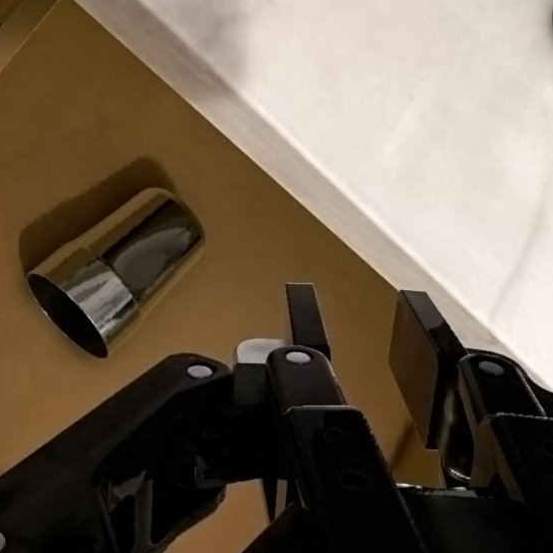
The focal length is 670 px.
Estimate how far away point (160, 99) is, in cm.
47.6
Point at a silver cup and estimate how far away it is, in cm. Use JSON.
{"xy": [136, 268], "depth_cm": 39.0}
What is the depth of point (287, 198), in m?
0.529
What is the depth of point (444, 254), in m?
0.327
